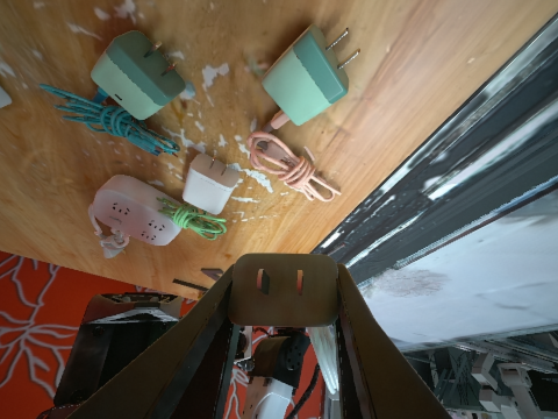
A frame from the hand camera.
Does the white plug seen at (217, 186) appear on the right-hand side relative to the gripper?
A) Yes B) No
B)
left/right distance from the fingertips to the white power socket seen at (115, 197)
A) 211mm to the left B) 211mm to the right
A)
How far in front of the end effector tip, along its axis, is the white power socket seen at (115, 197)?
A) 76mm B) 284mm C) 39mm D) 147mm
D)
How deep is the white plug seen at (217, 186) relative to the fingertips, in the gripper's pointing direction?
A) 30mm B) 62mm C) 130mm
C)
